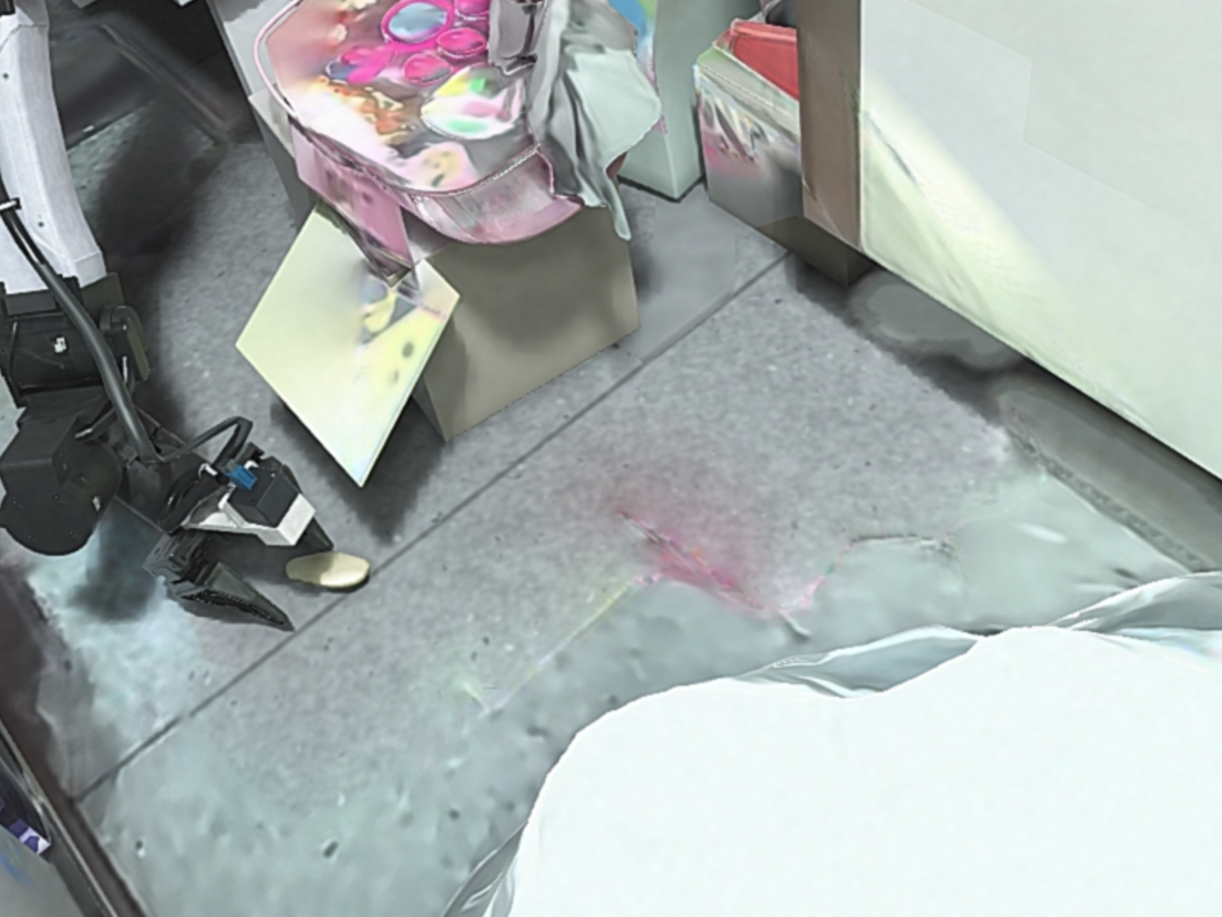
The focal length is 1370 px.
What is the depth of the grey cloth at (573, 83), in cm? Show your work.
True span ≈ 8.0 cm
Edges: (526, 106), (635, 54)
Span in the image = √((635 - 526)² + (106 - 54)²) = 121 px
Depth = focal length · true span / span in the image = 1370 · 8.0 / 121 = 90.6 cm
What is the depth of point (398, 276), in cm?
93.8
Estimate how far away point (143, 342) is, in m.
0.903
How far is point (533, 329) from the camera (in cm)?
105.0
